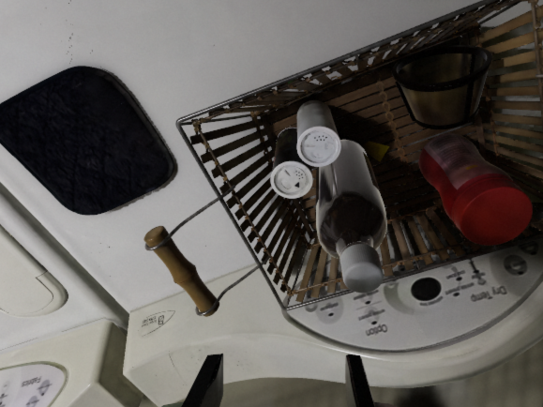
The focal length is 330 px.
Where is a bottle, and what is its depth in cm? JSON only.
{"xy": [344, 218], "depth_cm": 27.1}
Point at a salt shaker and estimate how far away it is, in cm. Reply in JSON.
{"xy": [315, 120], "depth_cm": 31.1}
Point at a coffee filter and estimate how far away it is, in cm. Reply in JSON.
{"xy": [446, 94], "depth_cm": 29.0}
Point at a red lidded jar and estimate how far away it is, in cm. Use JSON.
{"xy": [447, 153], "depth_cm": 36.0}
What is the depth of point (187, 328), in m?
0.47
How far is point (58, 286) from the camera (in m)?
0.48
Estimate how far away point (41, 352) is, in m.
0.52
